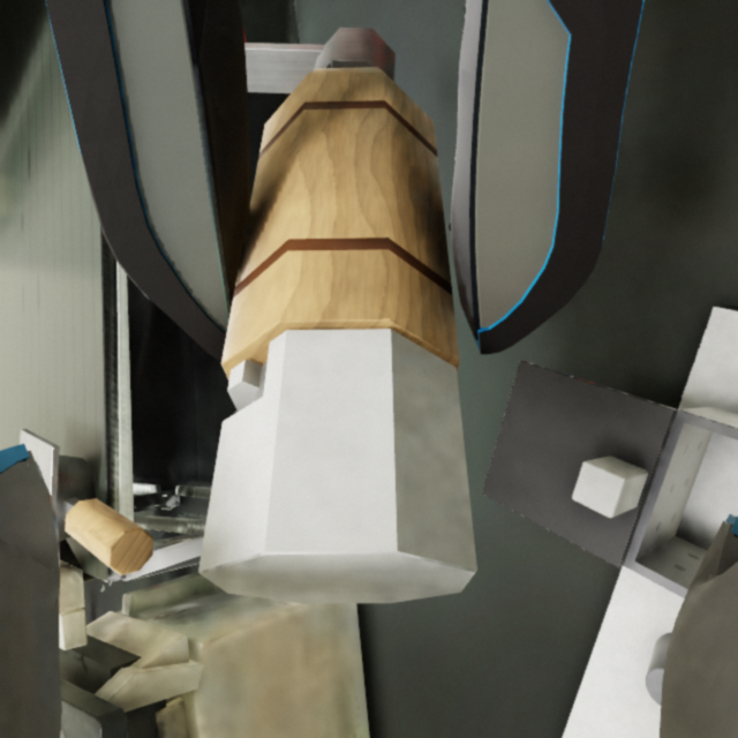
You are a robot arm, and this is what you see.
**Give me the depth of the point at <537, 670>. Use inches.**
10.4

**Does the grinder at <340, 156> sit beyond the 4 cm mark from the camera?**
Yes.

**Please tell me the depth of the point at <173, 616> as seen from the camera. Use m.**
0.329

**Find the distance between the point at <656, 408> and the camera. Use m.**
0.176

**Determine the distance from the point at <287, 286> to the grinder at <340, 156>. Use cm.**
3.6

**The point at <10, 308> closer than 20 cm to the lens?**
No.

